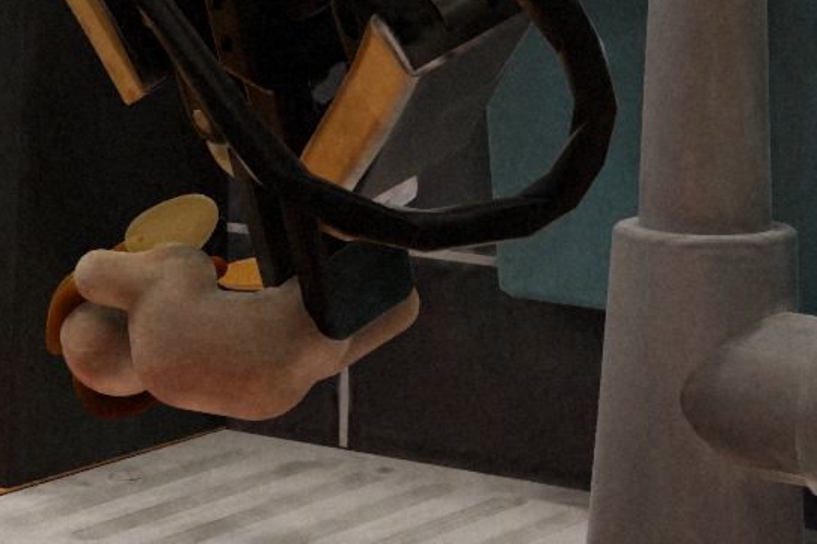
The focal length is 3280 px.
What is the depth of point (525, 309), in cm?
74.3
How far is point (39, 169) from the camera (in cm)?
73.2
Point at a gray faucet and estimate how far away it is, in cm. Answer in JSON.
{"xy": [703, 41], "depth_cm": 62.0}
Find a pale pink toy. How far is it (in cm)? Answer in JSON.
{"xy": [223, 348], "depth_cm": 62.6}
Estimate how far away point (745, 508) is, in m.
0.626
